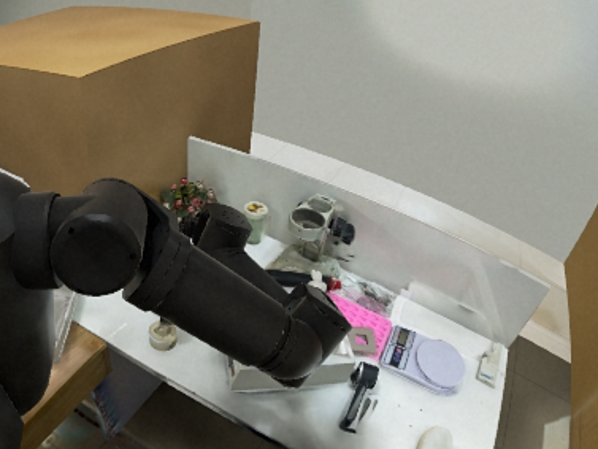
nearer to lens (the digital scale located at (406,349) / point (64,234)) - point (64,234)
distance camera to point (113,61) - 90.4 cm
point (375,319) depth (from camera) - 113.8 cm
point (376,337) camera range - 108.9 cm
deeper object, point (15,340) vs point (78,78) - point (78,78)
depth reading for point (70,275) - 35.6 cm
